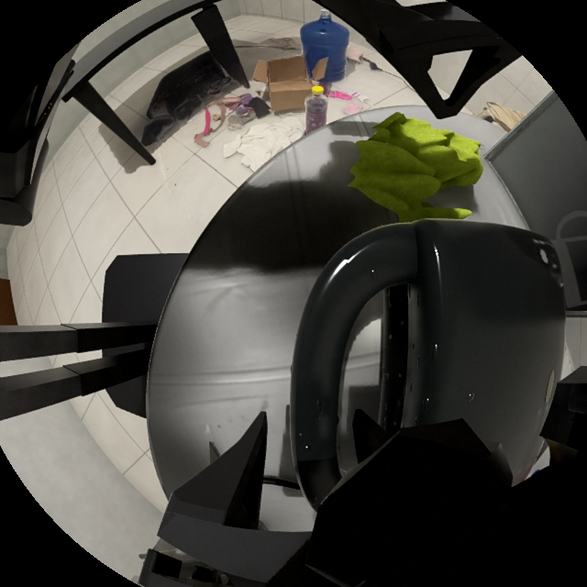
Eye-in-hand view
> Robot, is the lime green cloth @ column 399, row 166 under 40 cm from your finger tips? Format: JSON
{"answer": true}
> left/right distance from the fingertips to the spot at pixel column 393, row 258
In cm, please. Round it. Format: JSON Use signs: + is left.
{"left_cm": -4}
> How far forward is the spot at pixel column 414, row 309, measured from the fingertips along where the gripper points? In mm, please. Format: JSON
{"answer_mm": 8}
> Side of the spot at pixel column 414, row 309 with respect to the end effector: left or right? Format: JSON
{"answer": "right"}
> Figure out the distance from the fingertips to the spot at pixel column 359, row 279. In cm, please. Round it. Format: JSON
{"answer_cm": 8}
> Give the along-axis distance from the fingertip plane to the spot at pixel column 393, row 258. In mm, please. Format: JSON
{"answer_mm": 12}
